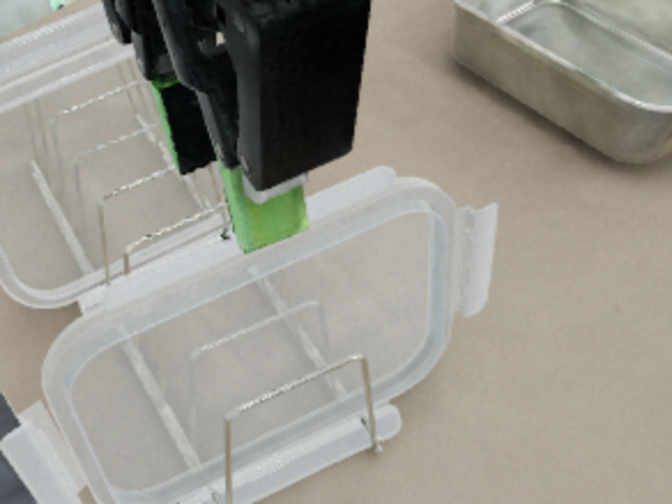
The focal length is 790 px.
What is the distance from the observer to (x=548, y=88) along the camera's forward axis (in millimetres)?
557

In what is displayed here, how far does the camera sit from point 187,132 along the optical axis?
0.28 meters

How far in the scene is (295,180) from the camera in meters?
0.23

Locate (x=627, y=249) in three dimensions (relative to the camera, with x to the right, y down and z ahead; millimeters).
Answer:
(159, -1, 511)

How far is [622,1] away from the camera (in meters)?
0.63

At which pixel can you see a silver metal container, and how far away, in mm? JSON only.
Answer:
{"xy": [631, 37], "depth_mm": 634}

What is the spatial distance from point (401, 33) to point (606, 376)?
1.032 ft

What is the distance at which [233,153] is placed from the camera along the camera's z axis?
0.712 feet

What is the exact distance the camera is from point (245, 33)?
6.49 inches

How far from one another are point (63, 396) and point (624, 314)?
0.32 metres

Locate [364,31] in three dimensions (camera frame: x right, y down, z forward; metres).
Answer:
(0.005, -0.048, 0.178)

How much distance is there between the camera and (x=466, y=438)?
42.9 cm

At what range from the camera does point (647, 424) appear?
1.442 ft
